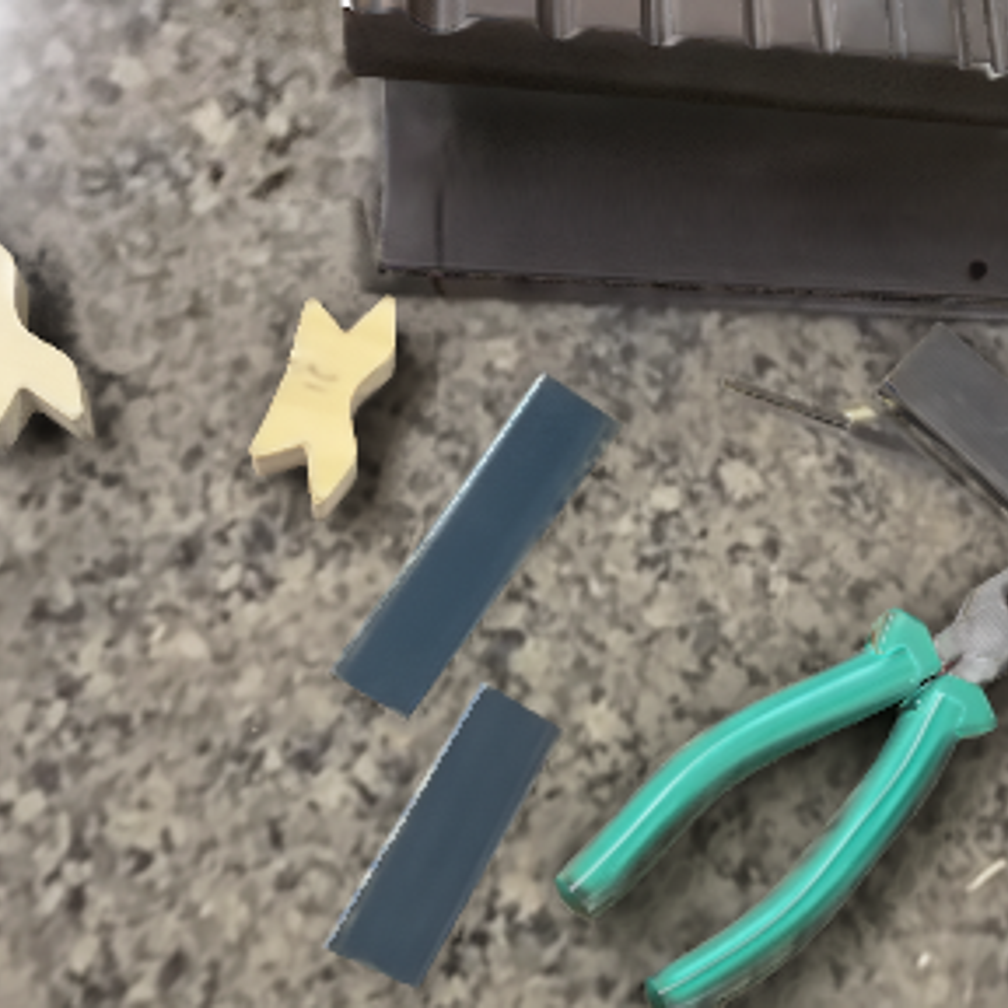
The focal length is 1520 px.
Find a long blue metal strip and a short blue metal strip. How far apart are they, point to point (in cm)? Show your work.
Long blue metal strip: at (523, 467), depth ≈ 41.2 cm
Short blue metal strip: at (411, 880), depth ≈ 37.4 cm
Gap in the image plane ≈ 10.5 cm
Depth gap = 41.2 − 37.4 = 3.8 cm
Straight-line distance = √(gap in the image plane² + depth gap²) = √(10.5² + 3.8²) = 11.2 cm
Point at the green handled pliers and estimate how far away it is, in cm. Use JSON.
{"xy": [708, 974], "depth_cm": 36.7}
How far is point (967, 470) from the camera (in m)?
0.439
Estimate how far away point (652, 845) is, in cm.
37.4
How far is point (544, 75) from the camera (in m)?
0.390
